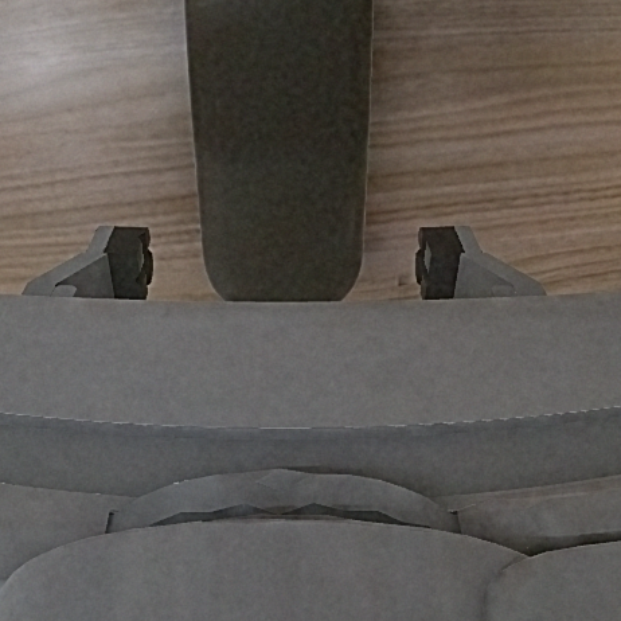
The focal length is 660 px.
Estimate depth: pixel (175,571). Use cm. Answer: 6.4 cm
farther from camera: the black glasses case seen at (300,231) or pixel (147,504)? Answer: the black glasses case seen at (300,231)
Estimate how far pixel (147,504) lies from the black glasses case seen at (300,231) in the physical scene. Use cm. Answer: 16.4 cm
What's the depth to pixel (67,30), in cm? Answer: 22.4 cm
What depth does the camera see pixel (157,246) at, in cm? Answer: 28.6 cm
